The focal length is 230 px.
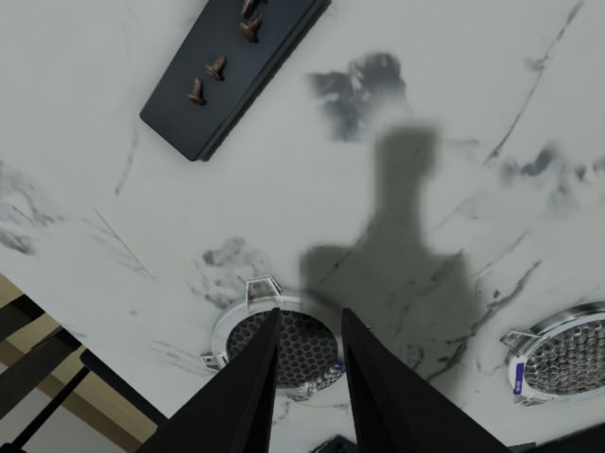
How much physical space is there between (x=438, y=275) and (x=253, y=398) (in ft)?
0.48

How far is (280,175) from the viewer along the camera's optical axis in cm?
13.2

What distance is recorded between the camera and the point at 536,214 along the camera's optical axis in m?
0.14

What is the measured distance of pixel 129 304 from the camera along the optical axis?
0.560 ft

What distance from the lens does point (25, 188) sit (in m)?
0.14

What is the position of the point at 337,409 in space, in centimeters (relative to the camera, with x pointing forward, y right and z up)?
(21.9, 3.4, -17.8)

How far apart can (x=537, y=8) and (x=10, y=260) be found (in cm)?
33.6

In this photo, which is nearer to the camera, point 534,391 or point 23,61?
point 23,61

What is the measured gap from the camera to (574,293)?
0.16m

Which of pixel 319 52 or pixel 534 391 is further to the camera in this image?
pixel 534 391

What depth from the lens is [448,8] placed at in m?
0.10

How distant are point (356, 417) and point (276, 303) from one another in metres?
0.09

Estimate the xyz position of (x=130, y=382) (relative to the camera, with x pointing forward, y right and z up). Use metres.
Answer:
(0.207, -0.157, -0.143)

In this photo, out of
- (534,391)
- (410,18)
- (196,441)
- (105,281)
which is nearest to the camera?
(196,441)

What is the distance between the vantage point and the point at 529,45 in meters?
0.11

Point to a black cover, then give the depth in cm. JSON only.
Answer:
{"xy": [277, 35], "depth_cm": 9.8}

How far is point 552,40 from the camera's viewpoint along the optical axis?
0.11m

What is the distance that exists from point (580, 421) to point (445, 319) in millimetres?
210

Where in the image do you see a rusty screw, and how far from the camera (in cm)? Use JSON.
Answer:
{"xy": [258, 17], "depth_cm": 9.4}
